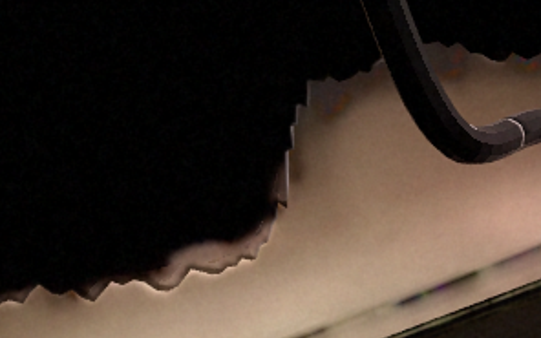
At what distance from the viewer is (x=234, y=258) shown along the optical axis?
5.82 inches

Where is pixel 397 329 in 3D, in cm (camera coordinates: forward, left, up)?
(14.9, -2.0, -2.5)

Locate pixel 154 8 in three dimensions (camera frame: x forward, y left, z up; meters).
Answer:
(0.130, 0.016, 0.022)

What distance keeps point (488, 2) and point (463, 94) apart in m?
0.014

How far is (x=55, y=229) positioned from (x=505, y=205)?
7.1 centimetres

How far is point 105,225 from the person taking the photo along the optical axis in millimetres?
144

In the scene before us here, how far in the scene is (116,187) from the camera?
0.143 meters

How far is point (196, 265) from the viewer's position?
5.80 inches

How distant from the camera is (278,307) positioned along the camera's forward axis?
148mm

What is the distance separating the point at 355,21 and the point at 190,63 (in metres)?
0.027

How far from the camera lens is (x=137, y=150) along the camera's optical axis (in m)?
0.142

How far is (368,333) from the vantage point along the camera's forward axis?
0.149 m

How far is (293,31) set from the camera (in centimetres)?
14.4

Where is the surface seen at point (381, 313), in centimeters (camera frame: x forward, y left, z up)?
(14.9, -1.7, -2.3)

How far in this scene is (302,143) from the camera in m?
0.151
